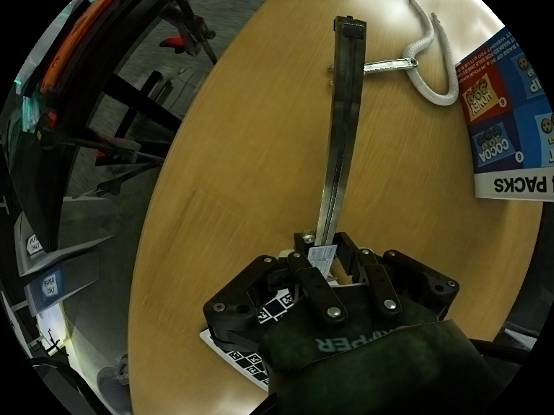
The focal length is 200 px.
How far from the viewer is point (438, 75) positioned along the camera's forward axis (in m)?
0.21

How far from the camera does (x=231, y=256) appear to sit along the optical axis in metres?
0.23

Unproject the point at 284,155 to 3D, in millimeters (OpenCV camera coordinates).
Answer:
(9, -59, 221)

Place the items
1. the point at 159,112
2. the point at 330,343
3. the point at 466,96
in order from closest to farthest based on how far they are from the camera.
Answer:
the point at 330,343
the point at 466,96
the point at 159,112

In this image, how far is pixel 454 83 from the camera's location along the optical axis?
0.628 feet

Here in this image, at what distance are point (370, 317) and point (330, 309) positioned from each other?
0.066 feet

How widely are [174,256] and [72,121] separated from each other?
8.81 inches

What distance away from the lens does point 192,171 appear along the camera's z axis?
0.735 feet

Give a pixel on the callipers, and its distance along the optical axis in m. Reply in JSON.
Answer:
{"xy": [338, 171], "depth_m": 0.120}

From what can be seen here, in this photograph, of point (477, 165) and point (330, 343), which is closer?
point (330, 343)

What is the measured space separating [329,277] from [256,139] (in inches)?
6.90

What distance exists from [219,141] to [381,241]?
23.2 centimetres

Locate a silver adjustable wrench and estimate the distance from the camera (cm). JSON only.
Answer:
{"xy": [402, 62], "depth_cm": 19.0}

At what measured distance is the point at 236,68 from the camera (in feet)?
0.70

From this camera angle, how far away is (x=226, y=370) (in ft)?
0.80

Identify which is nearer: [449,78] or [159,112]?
[449,78]

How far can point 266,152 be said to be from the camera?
221 mm

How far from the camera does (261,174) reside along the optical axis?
22.3 centimetres

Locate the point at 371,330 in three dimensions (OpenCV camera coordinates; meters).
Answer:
(0.038, 0.049, 0.064)
